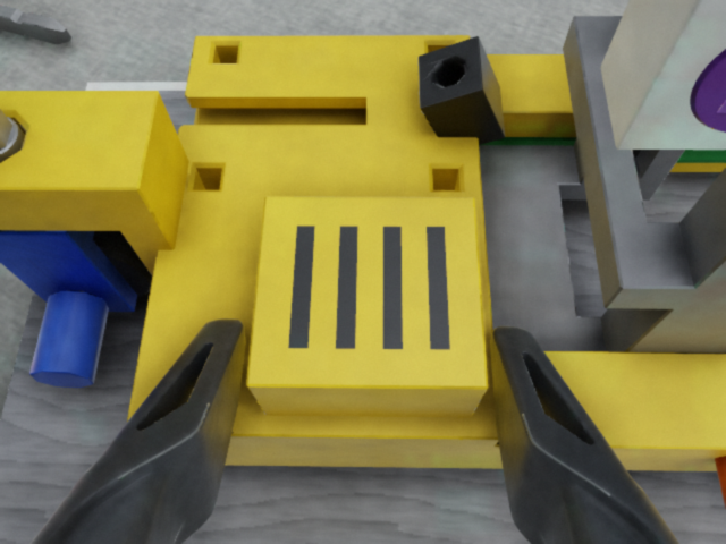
I'd like the distance from the camera to the blue toy component at x=74, y=353. Measure in cm. Roughly is fine. Answer in JSON. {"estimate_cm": 11}
Which of the surface at x=27, y=415 and the surface at x=72, y=69 is the camera farther from? Answer in JSON. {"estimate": "surface at x=72, y=69"}
Taking 5.7 centimeters as the threshold, is the surface at x=184, y=246 beyond it from the camera? Answer in JSON. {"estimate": true}
Which one's further back, the surface at x=641, y=518 or the surface at x=655, y=482? Answer in JSON. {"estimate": "surface at x=655, y=482"}
